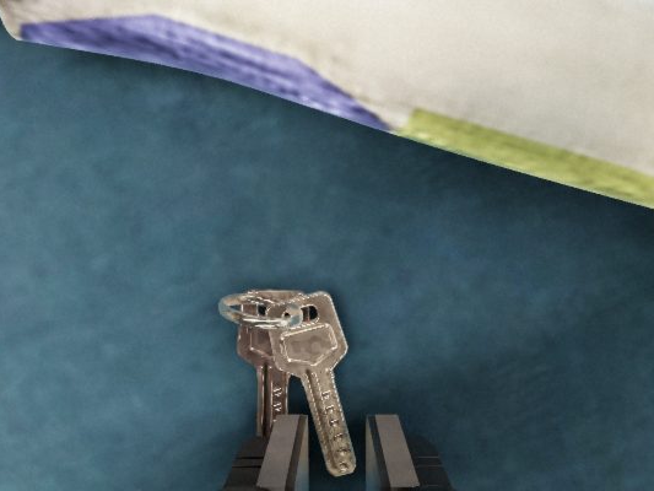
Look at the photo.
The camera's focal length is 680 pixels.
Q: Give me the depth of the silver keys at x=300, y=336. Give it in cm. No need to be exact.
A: about 15 cm
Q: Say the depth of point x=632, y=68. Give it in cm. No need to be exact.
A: about 11 cm
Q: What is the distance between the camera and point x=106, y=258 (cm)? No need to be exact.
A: about 15 cm
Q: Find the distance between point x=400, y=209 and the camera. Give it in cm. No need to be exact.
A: about 15 cm
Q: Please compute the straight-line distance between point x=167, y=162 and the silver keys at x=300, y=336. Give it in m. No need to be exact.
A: about 0.05 m
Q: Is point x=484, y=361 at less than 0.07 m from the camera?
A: no
